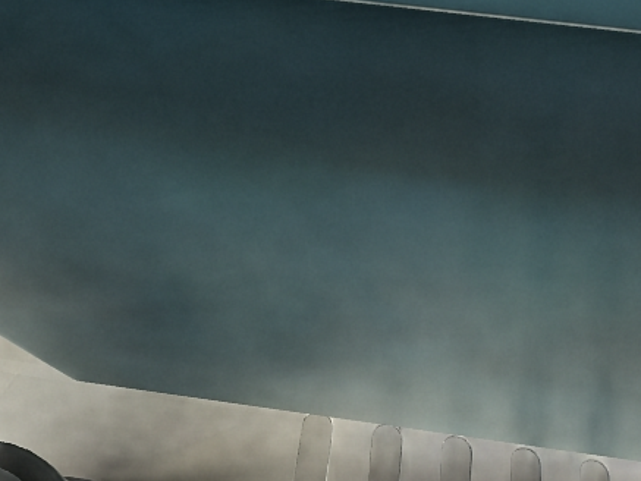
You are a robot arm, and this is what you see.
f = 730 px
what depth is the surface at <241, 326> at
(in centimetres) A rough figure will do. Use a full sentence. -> From where the picture was taken, the surface at <241, 326> is about 9 cm away.
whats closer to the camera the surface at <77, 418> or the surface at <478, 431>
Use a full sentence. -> From the camera's viewpoint, the closer of the surface at <77, 418> and the surface at <478, 431> is the surface at <478, 431>.
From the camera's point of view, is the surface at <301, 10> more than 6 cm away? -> no
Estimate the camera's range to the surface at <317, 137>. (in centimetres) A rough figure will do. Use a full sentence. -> The camera sees the surface at <317, 137> at a depth of 5 cm.
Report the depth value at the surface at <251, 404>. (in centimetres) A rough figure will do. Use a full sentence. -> The distance between the lens and the surface at <251, 404> is 14 cm.
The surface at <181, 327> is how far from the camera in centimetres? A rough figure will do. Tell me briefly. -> The surface at <181, 327> sits 9 cm from the camera.
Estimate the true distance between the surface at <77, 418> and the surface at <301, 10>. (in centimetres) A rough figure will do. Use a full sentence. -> distance from the surface at <77, 418> to the surface at <301, 10> is roughly 17 cm
